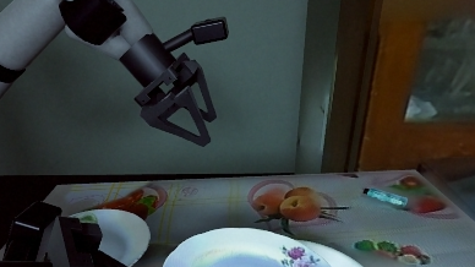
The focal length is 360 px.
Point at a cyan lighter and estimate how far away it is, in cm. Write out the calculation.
Location: (398, 199)
Endpoints: (363, 190), (406, 202)
Size in pixels = sqrt((406 - 363)**2 + (202 - 190)**2) = 45 px
Actual size ~ 7.5 cm
Depth = focal length * actual size / size in pixels = 360 * 7.5 / 45 = 60.0 cm
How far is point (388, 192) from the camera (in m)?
0.645
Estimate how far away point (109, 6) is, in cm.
39.2
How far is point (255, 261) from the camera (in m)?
0.375
